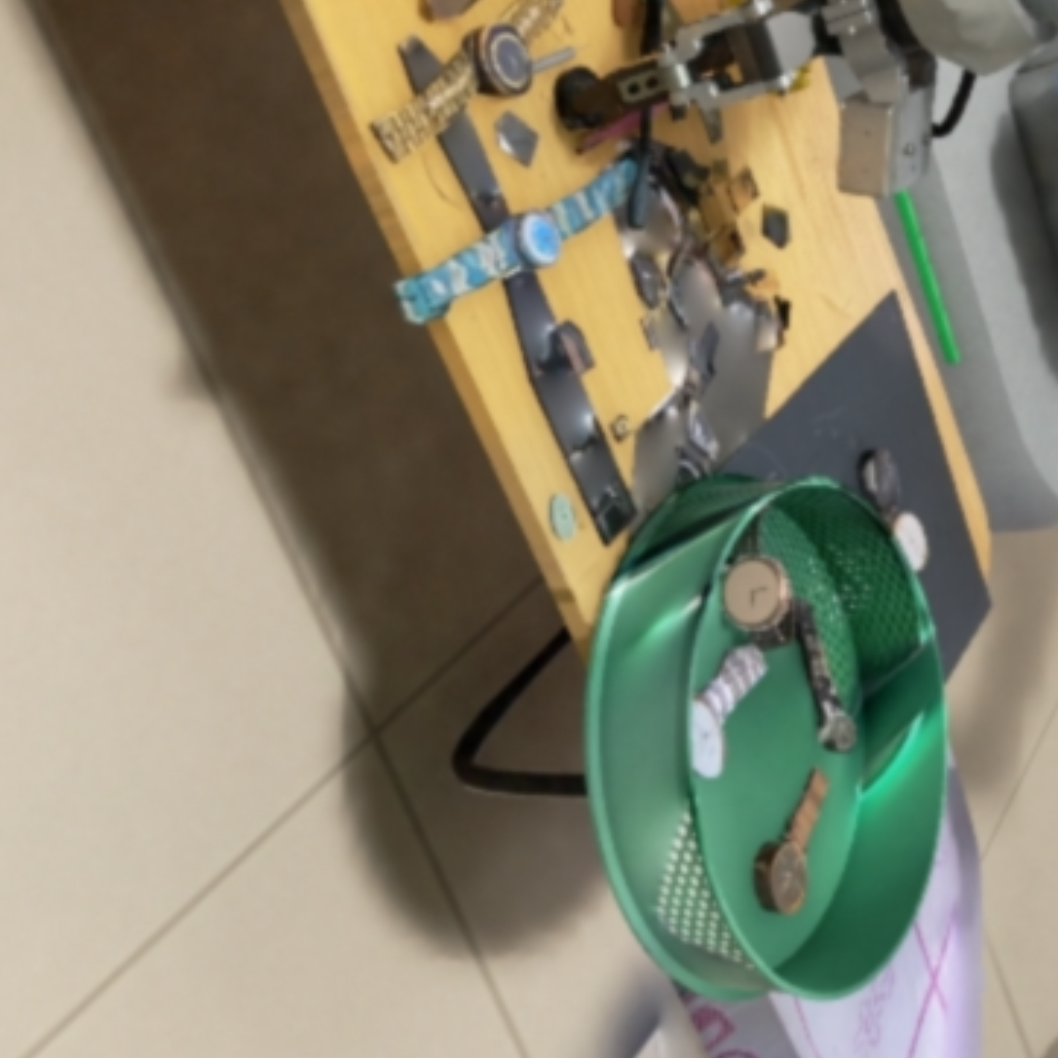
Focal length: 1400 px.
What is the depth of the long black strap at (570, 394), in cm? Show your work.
True size ≈ 13.4 cm
Edges: (521, 272), (624, 528)
Size in pixels = √((624 - 521)² + (528 - 272)²) = 276 px
Depth = focal length · true size / size in pixels = 1400 · 13.4 / 276 = 68.0 cm
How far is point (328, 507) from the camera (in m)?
0.867
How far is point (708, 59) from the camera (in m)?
0.671
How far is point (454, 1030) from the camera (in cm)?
90.0
